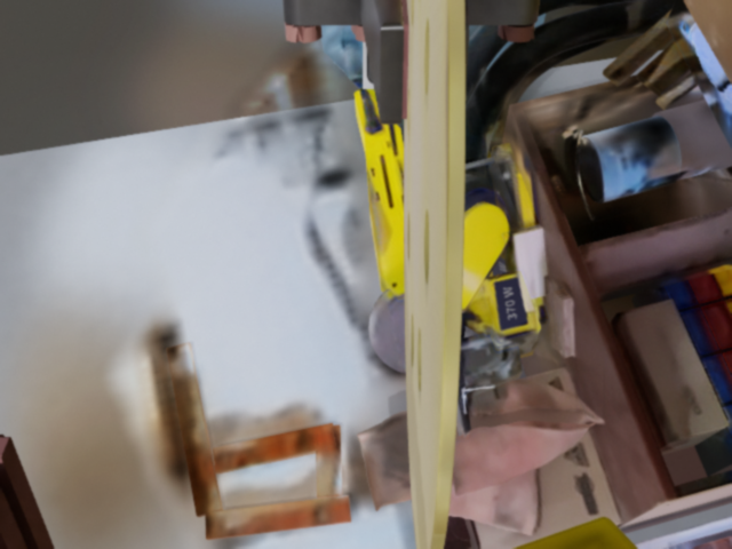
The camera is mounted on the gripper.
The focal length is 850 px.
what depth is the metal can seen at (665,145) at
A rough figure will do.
1.3m

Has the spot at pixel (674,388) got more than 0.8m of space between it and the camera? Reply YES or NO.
YES

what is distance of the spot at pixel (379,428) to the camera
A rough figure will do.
1.4m

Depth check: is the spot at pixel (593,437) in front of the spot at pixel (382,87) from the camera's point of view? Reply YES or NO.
NO

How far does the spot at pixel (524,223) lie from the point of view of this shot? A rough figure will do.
1.4m

